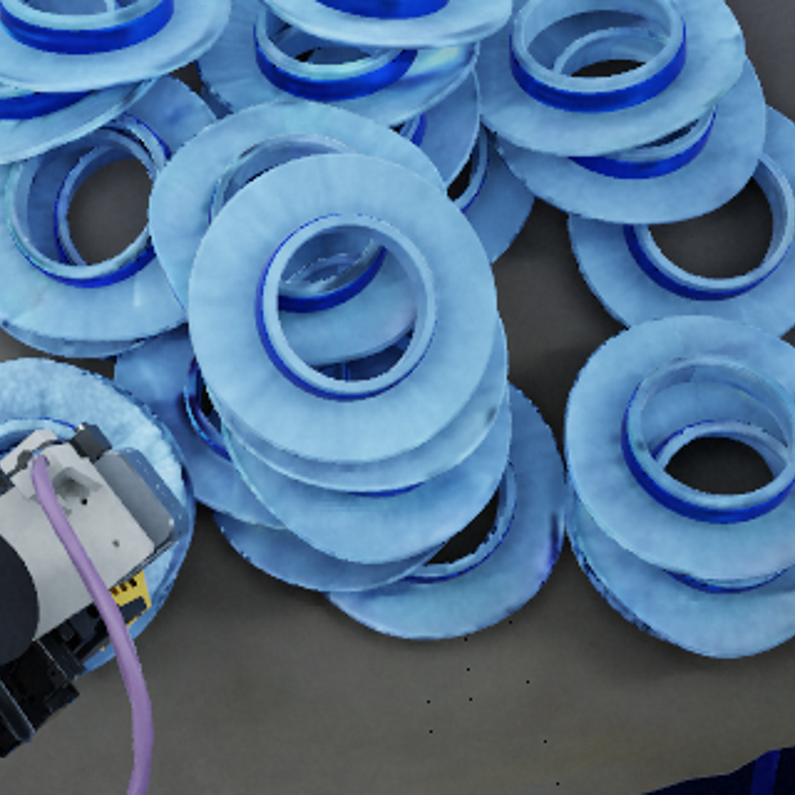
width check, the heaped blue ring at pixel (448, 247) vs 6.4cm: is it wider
yes
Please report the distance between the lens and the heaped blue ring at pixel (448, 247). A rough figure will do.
Close to 98cm.
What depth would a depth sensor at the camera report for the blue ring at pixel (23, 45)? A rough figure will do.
I'd estimate 102cm.
